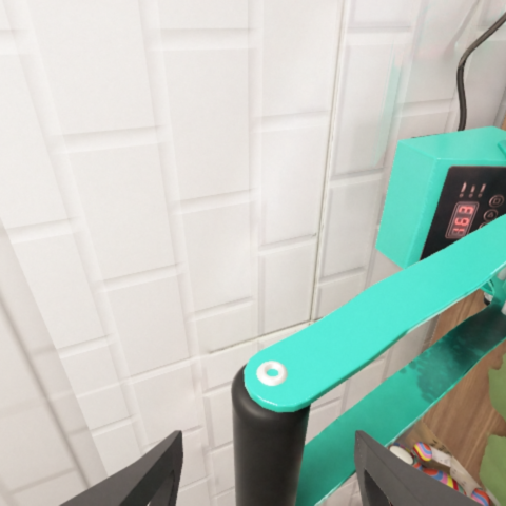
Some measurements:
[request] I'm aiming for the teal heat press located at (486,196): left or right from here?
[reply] Easy: right.
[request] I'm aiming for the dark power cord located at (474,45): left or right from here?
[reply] Easy: right.
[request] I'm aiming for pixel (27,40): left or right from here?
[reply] Easy: left.
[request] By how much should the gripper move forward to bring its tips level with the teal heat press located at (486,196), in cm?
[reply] Roughly 17.1 centimetres.
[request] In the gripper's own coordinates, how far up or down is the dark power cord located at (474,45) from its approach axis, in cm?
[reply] Move the gripper 22.7 centimetres up.
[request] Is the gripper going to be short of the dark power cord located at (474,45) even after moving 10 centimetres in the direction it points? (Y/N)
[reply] Y
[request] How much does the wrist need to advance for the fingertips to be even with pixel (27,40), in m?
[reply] Still 0.179 metres.
